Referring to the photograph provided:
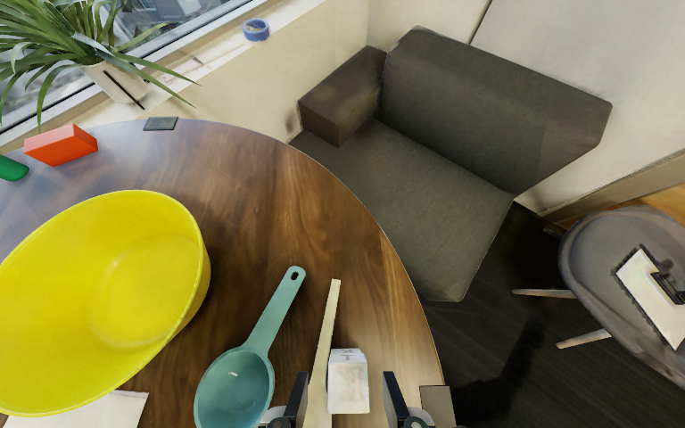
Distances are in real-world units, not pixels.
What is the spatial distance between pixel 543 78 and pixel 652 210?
2.572 ft

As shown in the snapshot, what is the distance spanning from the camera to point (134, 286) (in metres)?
0.23

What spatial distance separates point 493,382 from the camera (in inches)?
40.87

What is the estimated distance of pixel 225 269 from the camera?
239 millimetres

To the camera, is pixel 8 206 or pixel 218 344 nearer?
pixel 218 344

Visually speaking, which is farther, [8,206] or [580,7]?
[580,7]

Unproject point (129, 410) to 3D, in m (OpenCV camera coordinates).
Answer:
(-0.194, 0.179, 0.185)

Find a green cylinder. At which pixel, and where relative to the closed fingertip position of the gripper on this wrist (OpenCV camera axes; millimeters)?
(12, 170), offset (-457, -179, 137)

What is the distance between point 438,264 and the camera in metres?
0.90

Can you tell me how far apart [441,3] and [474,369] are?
1.80 metres

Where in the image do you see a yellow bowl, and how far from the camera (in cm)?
(55, 292), 19.7 cm

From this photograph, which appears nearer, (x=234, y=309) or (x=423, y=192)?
(x=234, y=309)

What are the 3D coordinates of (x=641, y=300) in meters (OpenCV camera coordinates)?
(1.110, 0.319, 0.753)

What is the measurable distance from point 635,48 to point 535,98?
0.31m

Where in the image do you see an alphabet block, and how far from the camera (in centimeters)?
(350, 374), 15.0 centimeters

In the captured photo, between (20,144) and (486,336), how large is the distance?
1962 millimetres

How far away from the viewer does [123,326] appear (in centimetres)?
21.1

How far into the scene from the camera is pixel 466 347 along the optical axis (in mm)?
1096

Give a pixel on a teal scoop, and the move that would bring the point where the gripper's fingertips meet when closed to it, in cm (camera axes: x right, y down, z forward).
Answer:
(234, 373), offset (-10.7, 3.4, 5.3)

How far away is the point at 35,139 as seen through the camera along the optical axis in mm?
278

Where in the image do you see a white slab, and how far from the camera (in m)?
(647,276), 0.782 m

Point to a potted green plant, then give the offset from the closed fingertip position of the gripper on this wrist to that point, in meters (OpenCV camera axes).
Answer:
(105,65), offset (-0.604, -0.496, 0.373)

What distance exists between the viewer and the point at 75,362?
17.7 cm
